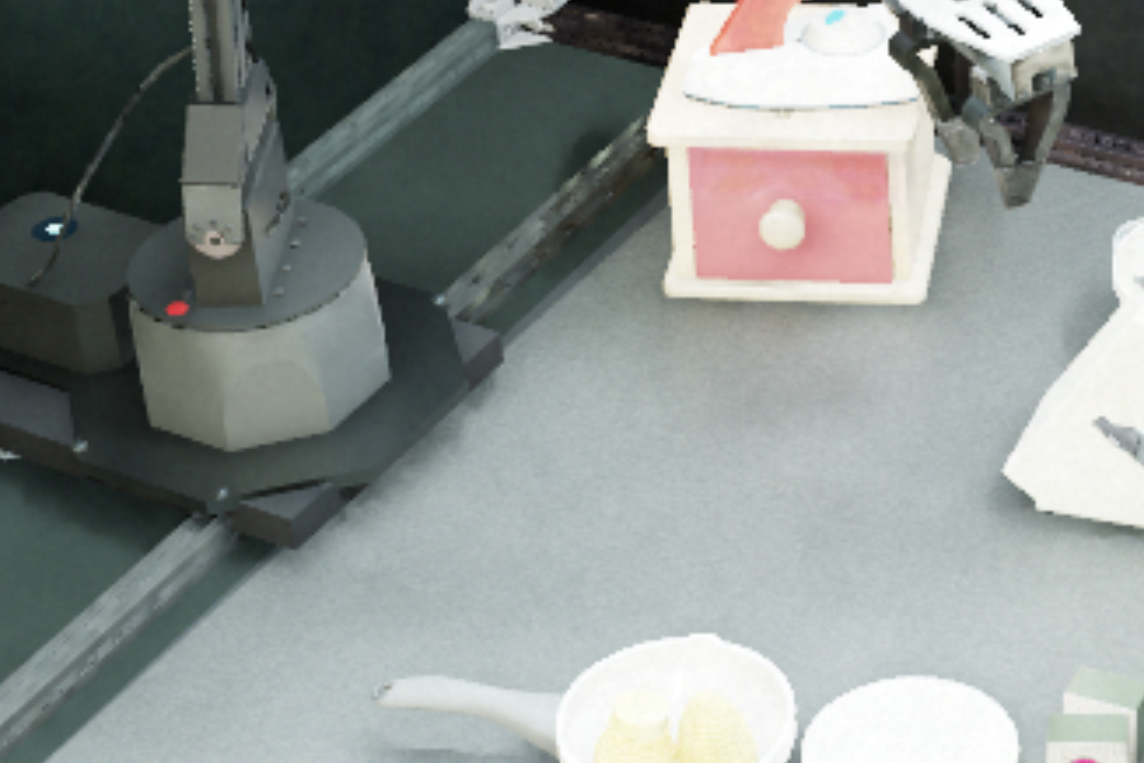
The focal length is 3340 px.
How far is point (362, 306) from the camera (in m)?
1.750
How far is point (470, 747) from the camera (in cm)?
158.8
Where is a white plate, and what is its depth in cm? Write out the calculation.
Pixel: (932, 733)
Edges: (801, 754), (1017, 754)
Span in the image = 1017 - 801 = 216 px
Real span ≈ 10.1 cm
Distance from the camera = focal length · real span / span in the image = 3340 · 10.1 / 216 = 156.2 cm
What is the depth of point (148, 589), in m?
1.663
